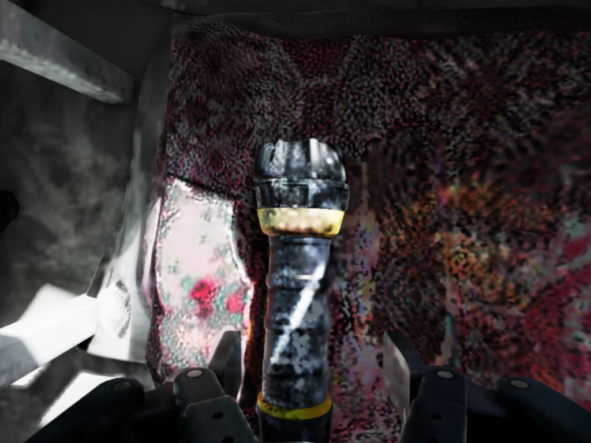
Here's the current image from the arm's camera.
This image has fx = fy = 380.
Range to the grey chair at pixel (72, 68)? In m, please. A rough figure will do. about 0.31 meters
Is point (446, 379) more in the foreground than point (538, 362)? yes
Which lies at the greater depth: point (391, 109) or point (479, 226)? point (391, 109)
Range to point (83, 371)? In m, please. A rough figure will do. about 0.39 meters
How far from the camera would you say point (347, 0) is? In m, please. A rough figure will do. about 0.35 meters
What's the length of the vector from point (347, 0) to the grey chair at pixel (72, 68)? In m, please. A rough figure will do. about 0.25 meters
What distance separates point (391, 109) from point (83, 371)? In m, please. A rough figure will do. about 0.39 meters
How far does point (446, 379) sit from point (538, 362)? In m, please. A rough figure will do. about 0.14 meters
